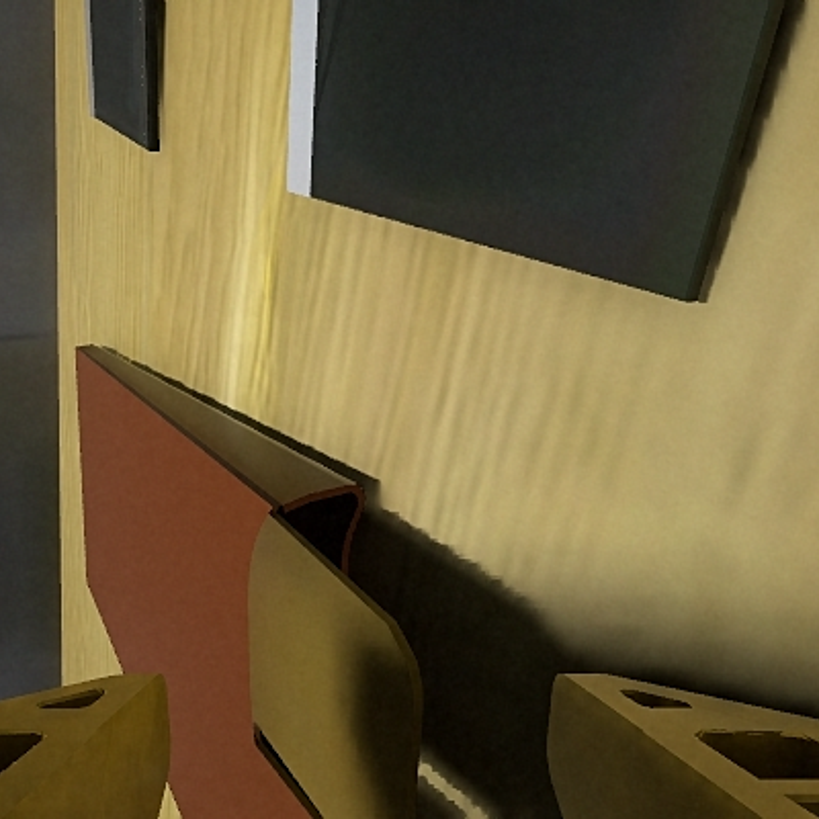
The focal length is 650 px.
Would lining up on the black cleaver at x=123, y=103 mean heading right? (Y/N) N
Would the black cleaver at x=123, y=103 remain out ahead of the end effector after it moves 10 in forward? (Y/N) N
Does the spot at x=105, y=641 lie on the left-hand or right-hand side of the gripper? left
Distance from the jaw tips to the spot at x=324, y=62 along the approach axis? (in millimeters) 63 mm
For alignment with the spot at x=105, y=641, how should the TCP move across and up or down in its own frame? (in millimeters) left 125 mm and down 150 mm
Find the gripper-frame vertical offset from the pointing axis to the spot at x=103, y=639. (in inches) down 5.9 in
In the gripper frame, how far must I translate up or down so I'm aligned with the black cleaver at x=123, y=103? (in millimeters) up 104 mm
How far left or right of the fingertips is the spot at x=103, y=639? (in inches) left 5.0 in
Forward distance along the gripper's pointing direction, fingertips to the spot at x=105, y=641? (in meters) 0.235 m
